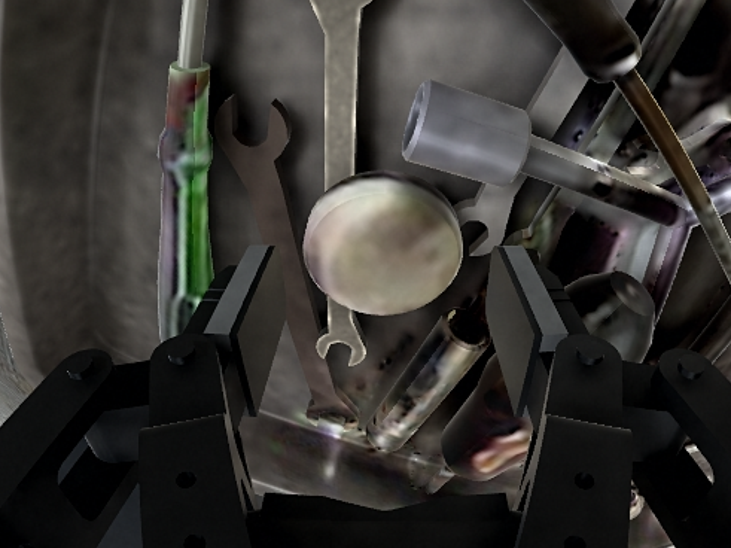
Input: What distance separates the green screwdriver seen at (179, 167) from the camera (metres)?
Output: about 0.11 m
Input: How long would a straight line from the small white round cap seen at (389, 234) to the green screwdriver seen at (179, 167) be (metres)?
Output: about 0.05 m
Input: Camera-to-point at (570, 517) range (metres)?
Output: about 0.05 m
Input: Based on this photo, what's the distance between the point at (369, 456) and the point at (375, 164) (metres)?
Output: about 0.14 m
Input: Please report the distance between the lens and the point at (383, 136). Report lengths in metres.
Output: about 0.12 m
